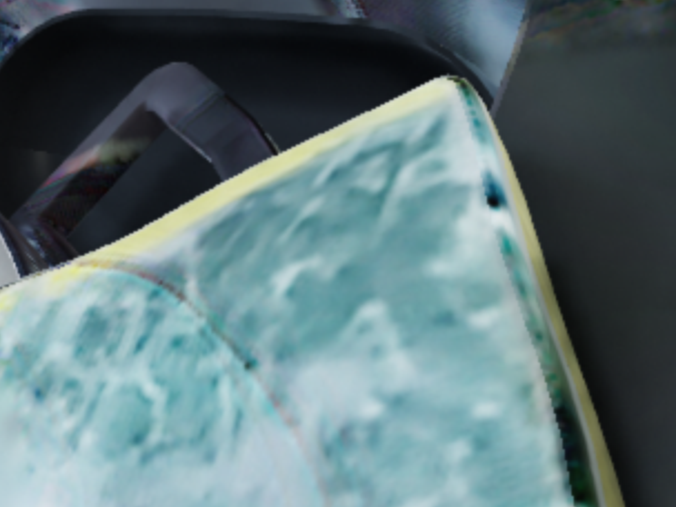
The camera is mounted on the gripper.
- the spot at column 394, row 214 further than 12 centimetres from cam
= yep
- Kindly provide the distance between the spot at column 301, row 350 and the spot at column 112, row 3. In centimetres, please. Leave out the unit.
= 25.8
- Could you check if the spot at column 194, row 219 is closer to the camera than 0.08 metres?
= nope
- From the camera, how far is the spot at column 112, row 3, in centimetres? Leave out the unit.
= 37.4
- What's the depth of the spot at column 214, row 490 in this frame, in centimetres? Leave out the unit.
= 14.3
